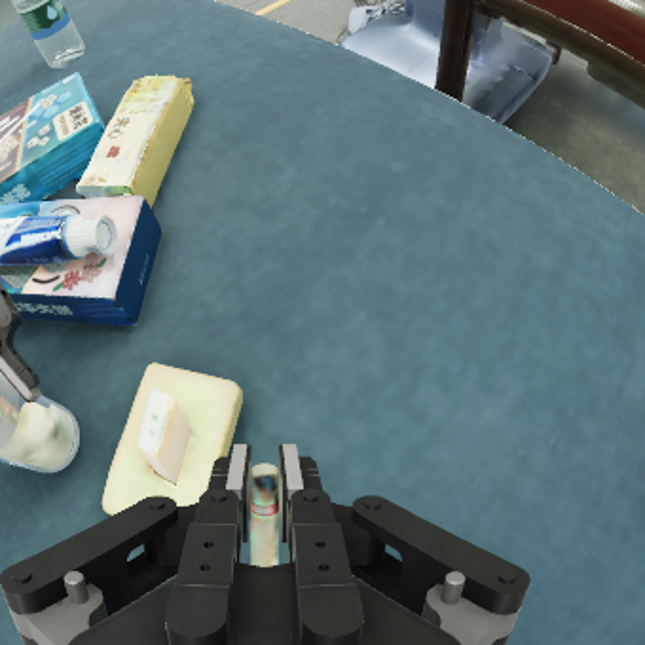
Which of the clear water bottle seen at 48,10 and the small block seen at 171,437 is at the front, depth-wise?
the small block
For the surface at 590,560 and the yellow snack pack seen at 126,162, which is farther from the camera?
the yellow snack pack seen at 126,162
How far would I have to move to get from the yellow snack pack seen at 126,162 to the small block seen at 171,437 in a straight line?
roughly 25.3 cm
Work out how far the clear water bottle seen at 48,10 is from the surface at 590,560.
roughly 83.6 cm
The surface at 365,528 is how far from the surface at 196,543?
roughly 4.9 cm
What distance is there between the surface at 109,623 and the surface at 190,118?
roughly 49.3 cm
Ranking the surface at 105,342 and the surface at 190,118 by distance from the camera, which comes out farther?
the surface at 190,118
